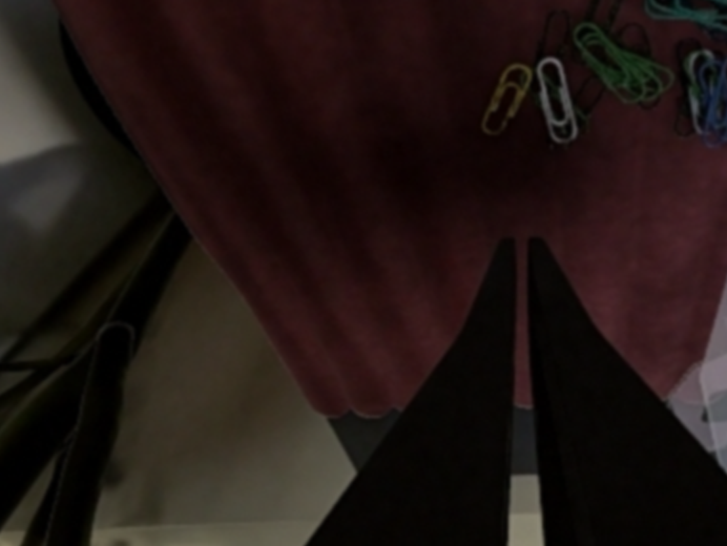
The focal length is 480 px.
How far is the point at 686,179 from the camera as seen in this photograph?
13.8 centimetres

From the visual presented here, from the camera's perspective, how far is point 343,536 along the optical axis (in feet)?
0.167

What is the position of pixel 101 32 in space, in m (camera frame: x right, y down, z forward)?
(-0.072, -0.072, 0.151)

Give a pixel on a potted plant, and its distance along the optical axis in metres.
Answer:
[57,528], 0.317 metres

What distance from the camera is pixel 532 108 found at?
5.27 inches

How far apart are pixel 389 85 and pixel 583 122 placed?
0.061 meters

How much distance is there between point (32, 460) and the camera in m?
0.338

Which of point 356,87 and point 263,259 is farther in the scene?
point 263,259

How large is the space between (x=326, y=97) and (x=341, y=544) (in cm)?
12.6

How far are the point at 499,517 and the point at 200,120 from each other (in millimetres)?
154

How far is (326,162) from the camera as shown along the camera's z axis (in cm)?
16.9

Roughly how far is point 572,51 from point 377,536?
0.118 m

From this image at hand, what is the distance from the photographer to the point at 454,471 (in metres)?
0.053

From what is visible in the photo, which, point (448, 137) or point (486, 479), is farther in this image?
point (448, 137)

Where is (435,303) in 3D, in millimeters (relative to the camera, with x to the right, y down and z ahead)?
(34, 10, 216)

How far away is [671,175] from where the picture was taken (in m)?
0.138

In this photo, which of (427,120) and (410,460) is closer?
(410,460)

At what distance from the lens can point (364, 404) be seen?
11.34 inches
